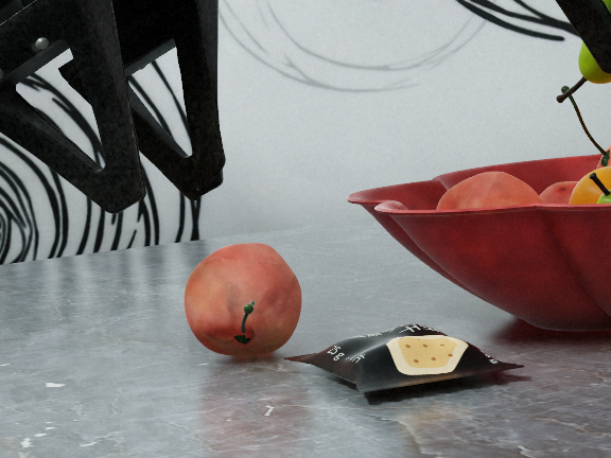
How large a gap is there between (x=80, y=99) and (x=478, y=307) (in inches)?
20.54

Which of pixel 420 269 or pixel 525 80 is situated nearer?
pixel 420 269

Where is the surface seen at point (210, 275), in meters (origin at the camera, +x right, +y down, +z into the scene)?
(-0.034, 0.016, 0.647)

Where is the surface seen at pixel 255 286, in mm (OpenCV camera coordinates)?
(-18, 20, 643)

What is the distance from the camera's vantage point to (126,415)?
1.885 ft

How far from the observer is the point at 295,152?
47.76 inches

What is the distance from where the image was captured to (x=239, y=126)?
47.44 inches

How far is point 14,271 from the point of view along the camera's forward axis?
1.053 metres

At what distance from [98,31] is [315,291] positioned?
0.788 ft

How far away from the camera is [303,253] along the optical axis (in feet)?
3.229

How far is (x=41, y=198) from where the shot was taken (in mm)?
1180

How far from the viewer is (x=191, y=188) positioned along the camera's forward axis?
27.63 inches

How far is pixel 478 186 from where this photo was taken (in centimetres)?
68.7

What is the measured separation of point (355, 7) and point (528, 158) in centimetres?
15.8

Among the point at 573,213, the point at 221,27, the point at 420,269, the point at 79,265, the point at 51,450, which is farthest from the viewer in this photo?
the point at 221,27

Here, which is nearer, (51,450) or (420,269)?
(51,450)

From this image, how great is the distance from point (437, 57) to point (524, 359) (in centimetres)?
65.1
